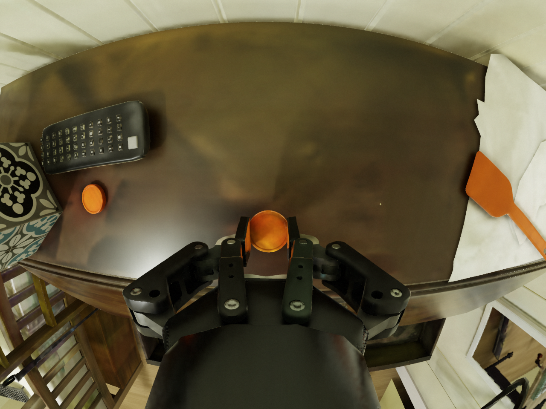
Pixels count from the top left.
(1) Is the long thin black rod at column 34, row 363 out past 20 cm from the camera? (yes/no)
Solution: Yes
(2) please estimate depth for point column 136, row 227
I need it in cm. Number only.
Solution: 23
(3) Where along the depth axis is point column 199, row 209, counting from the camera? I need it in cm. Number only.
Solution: 23
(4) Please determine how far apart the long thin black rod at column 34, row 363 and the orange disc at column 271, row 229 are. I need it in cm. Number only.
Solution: 112
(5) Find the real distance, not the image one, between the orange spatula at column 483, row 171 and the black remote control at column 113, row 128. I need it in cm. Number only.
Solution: 38
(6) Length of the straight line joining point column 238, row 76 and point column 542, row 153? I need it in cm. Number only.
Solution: 42
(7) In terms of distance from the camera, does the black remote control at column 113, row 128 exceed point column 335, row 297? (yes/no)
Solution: No
